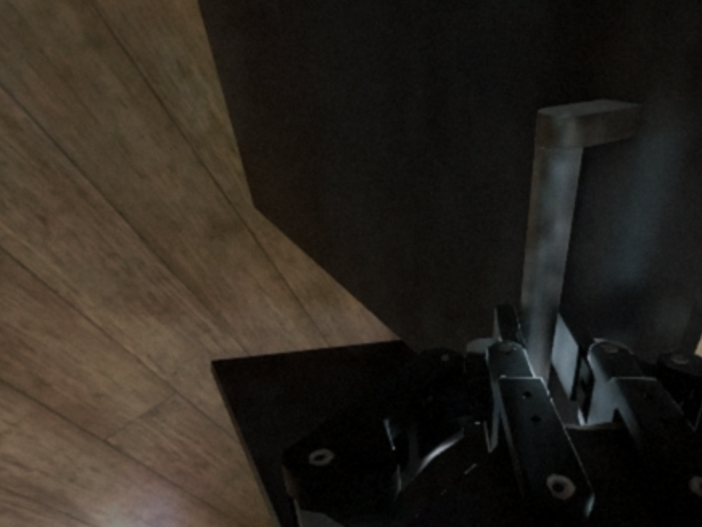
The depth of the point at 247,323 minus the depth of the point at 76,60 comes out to 201 millimeters.
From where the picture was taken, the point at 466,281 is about 227 millimeters away.
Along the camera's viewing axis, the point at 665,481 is 58 millimeters out.
